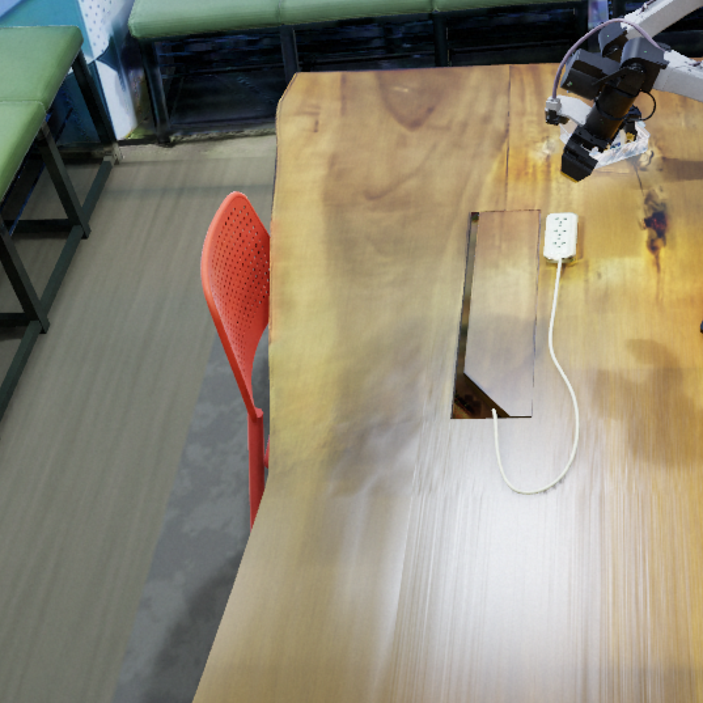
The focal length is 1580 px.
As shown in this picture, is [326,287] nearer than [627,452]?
No

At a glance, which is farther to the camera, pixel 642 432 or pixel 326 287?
pixel 326 287

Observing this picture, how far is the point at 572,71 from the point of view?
2630 millimetres

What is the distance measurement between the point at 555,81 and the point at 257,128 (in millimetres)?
2338

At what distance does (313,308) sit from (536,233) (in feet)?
1.570

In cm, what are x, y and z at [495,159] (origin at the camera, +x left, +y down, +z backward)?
(-31.0, -41.4, -337.6)

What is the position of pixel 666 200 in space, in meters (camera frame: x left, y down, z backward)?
(-0.642, -0.306, -3.183)

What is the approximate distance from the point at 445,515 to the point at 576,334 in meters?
0.496

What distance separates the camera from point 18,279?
4209 millimetres

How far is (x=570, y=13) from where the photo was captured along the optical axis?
5.045 metres

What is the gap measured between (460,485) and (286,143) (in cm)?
115.8

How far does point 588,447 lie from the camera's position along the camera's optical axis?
2.690 m

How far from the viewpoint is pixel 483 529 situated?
2581 mm

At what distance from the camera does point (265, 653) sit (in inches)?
96.48

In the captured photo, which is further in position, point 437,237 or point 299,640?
point 437,237

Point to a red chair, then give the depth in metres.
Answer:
(225,265), 3.182 metres

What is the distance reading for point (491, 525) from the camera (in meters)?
2.585

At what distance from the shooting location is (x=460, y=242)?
3169mm
